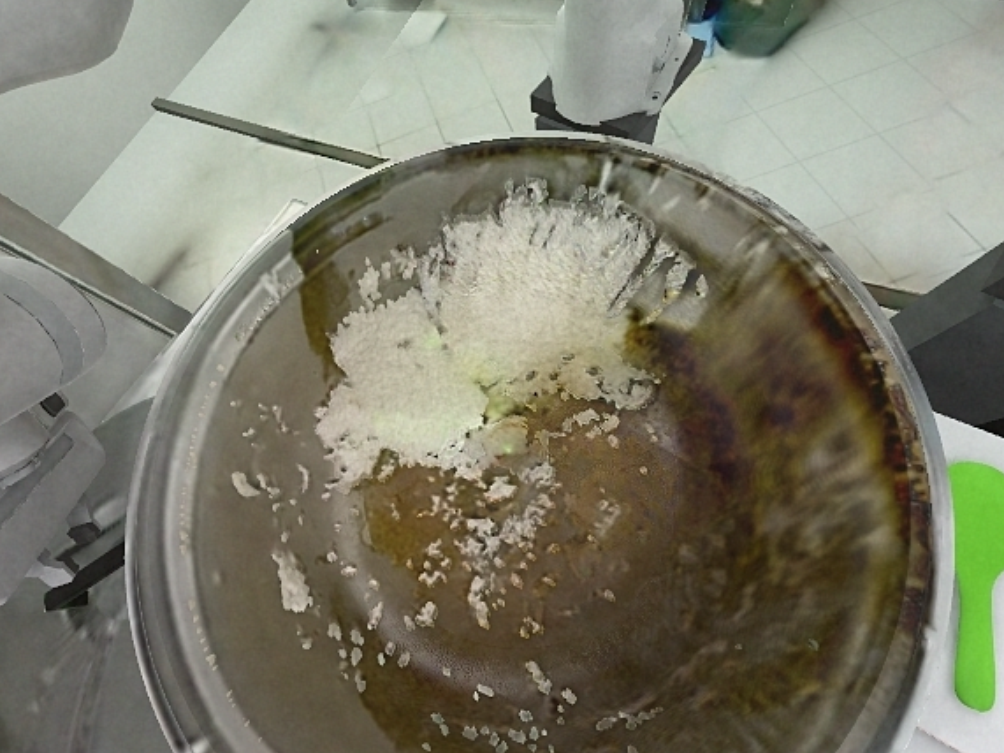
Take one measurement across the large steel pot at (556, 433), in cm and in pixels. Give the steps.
Actual size: about 45.8 cm
Edge pixels: (124, 550), (954, 550)
Apparent size = 954 - 124 = 830 px
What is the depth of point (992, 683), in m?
0.32
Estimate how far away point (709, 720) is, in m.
0.23
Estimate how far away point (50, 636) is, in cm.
42.8
